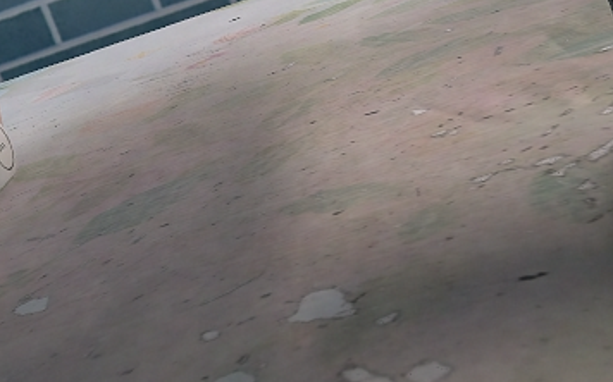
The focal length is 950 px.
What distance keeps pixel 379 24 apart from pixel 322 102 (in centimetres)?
12.5

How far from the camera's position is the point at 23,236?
0.32m

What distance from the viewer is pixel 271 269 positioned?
0.23 metres

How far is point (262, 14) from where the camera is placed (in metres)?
0.65

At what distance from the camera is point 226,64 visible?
50.9 cm

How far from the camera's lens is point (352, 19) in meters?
0.52

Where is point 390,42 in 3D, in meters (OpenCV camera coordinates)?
(0.037, -0.065, 0.430)

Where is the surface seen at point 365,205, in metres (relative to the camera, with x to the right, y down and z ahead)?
(0.015, 0.004, 0.246)

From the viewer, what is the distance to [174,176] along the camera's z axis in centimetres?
33.1

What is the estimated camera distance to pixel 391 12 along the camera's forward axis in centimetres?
49.7

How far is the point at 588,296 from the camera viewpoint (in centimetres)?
16.9

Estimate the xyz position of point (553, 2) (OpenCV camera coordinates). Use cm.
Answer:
(10.0, -7.6, 40.0)

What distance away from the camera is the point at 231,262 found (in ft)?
0.78
